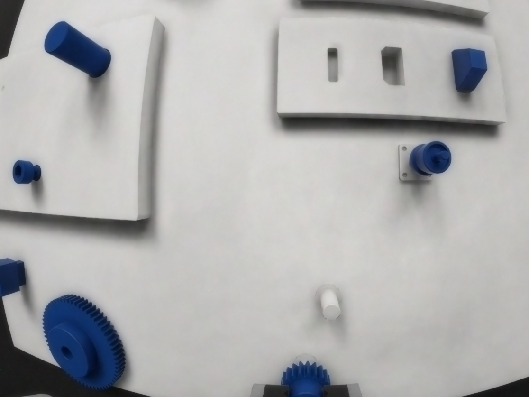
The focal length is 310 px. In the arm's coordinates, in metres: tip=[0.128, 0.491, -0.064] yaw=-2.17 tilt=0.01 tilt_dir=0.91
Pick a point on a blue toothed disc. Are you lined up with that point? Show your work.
Blue toothed disc: pixel (86, 350)
Going straight down, the gripper lands at: (305, 384)
Offset right in the picture ≈ -0.121 m
Offset up in the picture ≈ -0.002 m
Picture right, in the arm's axes = (cos(yaw), sin(yaw)) = (cos(-2.17), sin(-2.17)) = (-0.564, -0.826)
Picture up, in the arm's axes = (-sin(yaw), cos(yaw)) = (0.826, -0.564)
Move = offset right * picture right + offset up * picture up = -0.121 * (-0.564, -0.826) + (-0.002) * (0.826, -0.564) = (0.067, 0.101) m
Target = tip + move = (0.128, 0.491) + (0.067, 0.101) = (0.195, 0.592) m
Length of the move = sqrt(0.067^2 + 0.101^2) = 0.121 m
Lined up (within 0.02 m)? 0.121 >= 0.02, so no
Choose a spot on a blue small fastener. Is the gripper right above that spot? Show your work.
Blue small fastener: pixel (28, 171)
Going straight down, the gripper lands at: (305, 384)
Offset right in the picture ≈ -0.146 m
Offset up in the picture ≈ 0.097 m
Picture right, in the arm's axes = (cos(yaw), sin(yaw)) = (cos(-2.17), sin(-2.17)) = (-0.564, -0.826)
Picture up, in the arm's axes = (-sin(yaw), cos(yaw)) = (0.826, -0.564)
Move = offset right * picture right + offset up * picture up = -0.146 * (-0.564, -0.826) + 0.097 * (0.826, -0.564) = (0.162, 0.066) m
Target = tip + move = (0.128, 0.491) + (0.162, 0.066) = (0.290, 0.557) m
Length of the move = sqrt(0.162^2 + 0.066^2) = 0.175 m
Lined up (within 0.02 m)? 0.175 >= 0.02, so no
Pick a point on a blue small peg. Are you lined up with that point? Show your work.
Blue small peg: pixel (467, 78)
Going straight down, the gripper lands at: (305, 384)
Offset right in the picture ≈ 0.076 m
Offset up in the picture ≈ 0.139 m
Picture right, in the arm's axes = (cos(yaw), sin(yaw)) = (cos(-2.17), sin(-2.17)) = (-0.564, -0.826)
Picture up, in the arm's axes = (-sin(yaw), cos(yaw)) = (0.826, -0.564)
Move = offset right * picture right + offset up * picture up = 0.076 * (-0.564, -0.826) + 0.139 * (0.826, -0.564) = (0.072, -0.141) m
Target = tip + move = (0.128, 0.491) + (0.072, -0.141) = (0.200, 0.350) m
Length of the move = sqrt(0.072^2 + (-0.141)^2) = 0.158 m
Lined up (within 0.02 m)? 0.158 >= 0.02, so no
